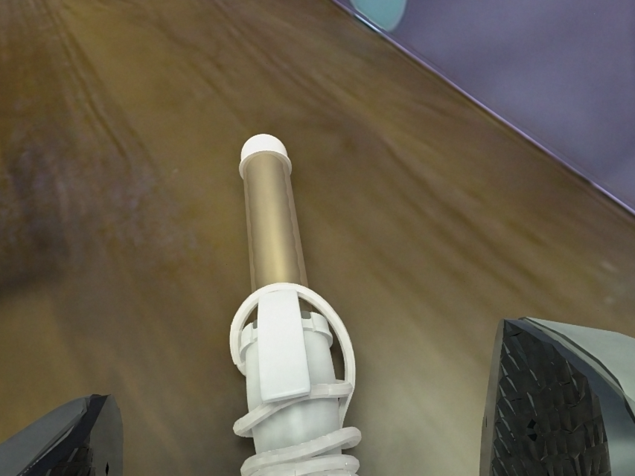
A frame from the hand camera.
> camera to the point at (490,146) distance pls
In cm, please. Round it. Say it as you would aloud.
twenty-five centimetres
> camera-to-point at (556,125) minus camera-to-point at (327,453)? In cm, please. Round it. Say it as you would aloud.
eleven centimetres
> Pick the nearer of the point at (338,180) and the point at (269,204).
the point at (269,204)
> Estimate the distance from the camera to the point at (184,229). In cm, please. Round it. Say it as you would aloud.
twenty-three centimetres
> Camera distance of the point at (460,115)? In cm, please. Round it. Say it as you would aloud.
twenty-seven centimetres
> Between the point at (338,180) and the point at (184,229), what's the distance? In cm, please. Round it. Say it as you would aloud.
nine centimetres
